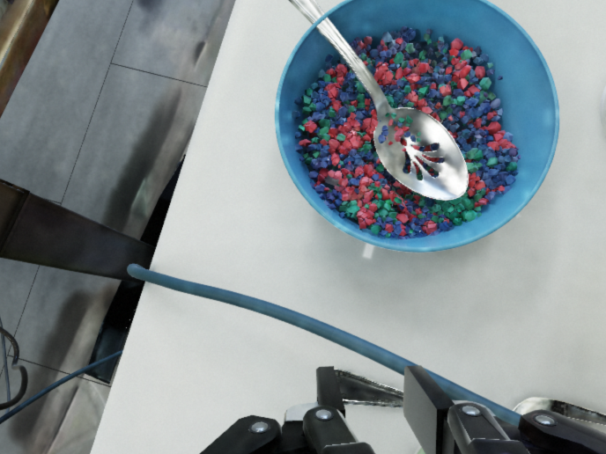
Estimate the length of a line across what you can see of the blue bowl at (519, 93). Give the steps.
Physical span ~ 17.8 cm
Opposite edges: (275, 117), (559, 117)
Span in pixels = 559 - 275 = 284 px
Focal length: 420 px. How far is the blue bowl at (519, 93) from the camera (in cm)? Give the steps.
Distance from the camera = focal length * physical span / span in pixels = 420 * 17.8 / 284 = 26.3 cm
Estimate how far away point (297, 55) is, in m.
0.271
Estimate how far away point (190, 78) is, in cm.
127.4
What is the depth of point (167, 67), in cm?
128.2
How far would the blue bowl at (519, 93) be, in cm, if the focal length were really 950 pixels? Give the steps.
Distance from the camera = focal length * physical span / span in pixels = 950 * 17.8 / 284 = 59.5 cm
